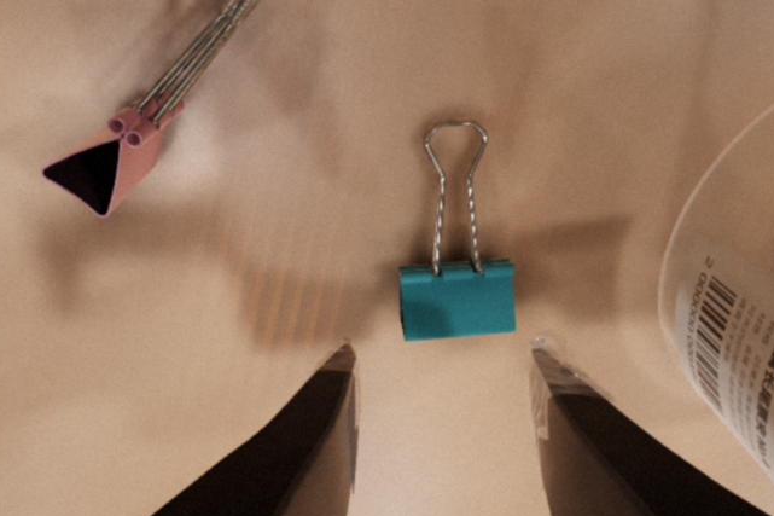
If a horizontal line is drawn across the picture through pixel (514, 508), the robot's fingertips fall above it.
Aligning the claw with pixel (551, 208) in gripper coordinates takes 25 mm to the right and 22 mm up.
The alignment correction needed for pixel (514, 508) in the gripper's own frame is 25 mm to the right and 76 mm down.
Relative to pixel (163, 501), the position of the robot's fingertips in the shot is higher.
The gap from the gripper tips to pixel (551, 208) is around 47 mm.
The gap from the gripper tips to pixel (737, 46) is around 90 mm.
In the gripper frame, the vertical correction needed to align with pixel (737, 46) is 56 mm up.
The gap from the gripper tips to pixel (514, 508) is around 88 mm.
